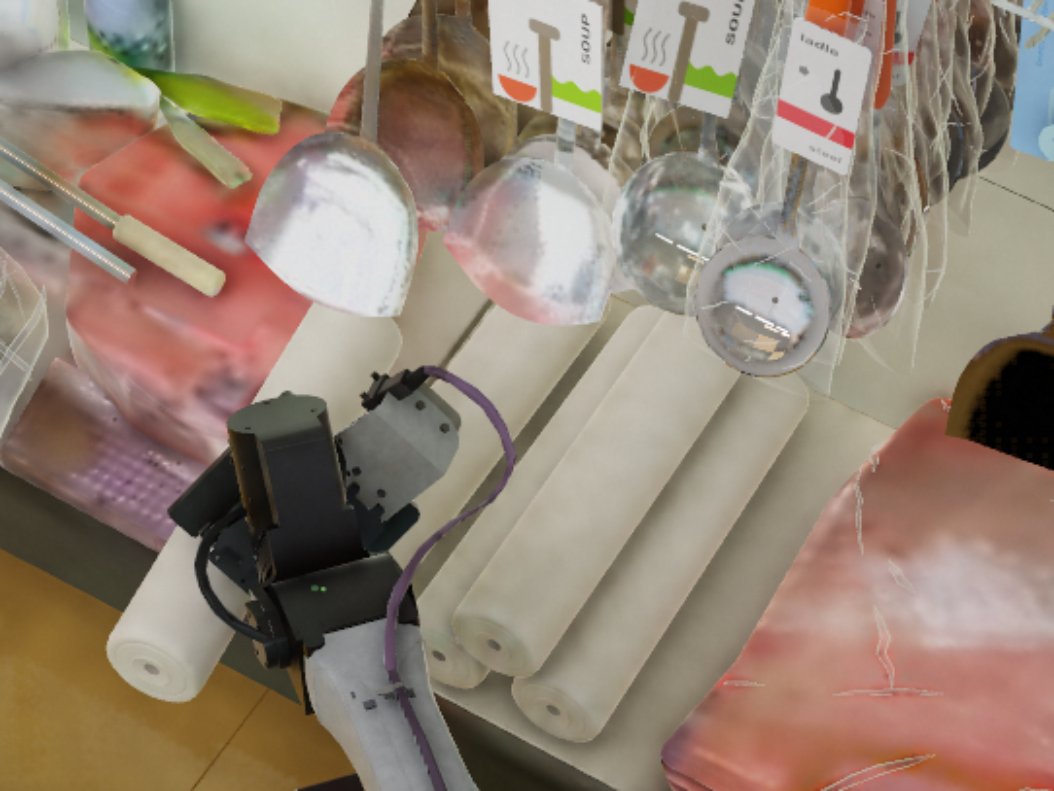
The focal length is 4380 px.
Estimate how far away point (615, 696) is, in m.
2.673
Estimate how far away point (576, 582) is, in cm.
265.2
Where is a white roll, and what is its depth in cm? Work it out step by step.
Pixel: (669, 420)
Opposite edges: (554, 469), (636, 526)
Size in pixels = sqrt((636 - 554)^2 + (526 - 469)^2) = 100 px
Actual size ≈ 6.2 cm
Distance from the camera = focal length * actual size / size in pixels = 4380 * 6.2 / 100 = 271.6 cm
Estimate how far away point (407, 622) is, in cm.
233.0
